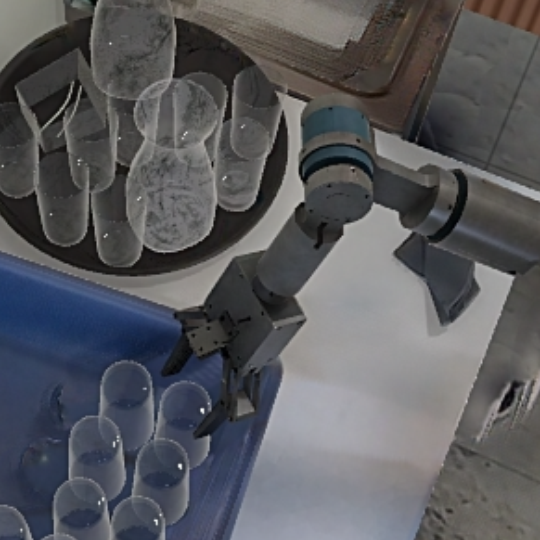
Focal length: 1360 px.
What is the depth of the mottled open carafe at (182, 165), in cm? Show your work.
Actual size ≈ 9.0 cm
Opposite edges: (132, 165), (211, 165)
Size in the image = 211 − 132 = 79 px
Depth = focal length × actual size ÷ size in the image = 1360 × 9.0 ÷ 79 = 154.9 cm
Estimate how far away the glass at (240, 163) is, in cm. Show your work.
Actual size ≈ 5.8 cm
Opposite edges: (213, 162), (263, 165)
Size in the image = √((263 − 213)² + (165 − 162)²) = 50 px
Depth = focal length × actual size ÷ size in the image = 1360 × 5.8 ÷ 50 = 157.8 cm
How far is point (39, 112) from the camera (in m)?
1.72
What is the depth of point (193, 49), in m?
1.76
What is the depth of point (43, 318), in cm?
152.9
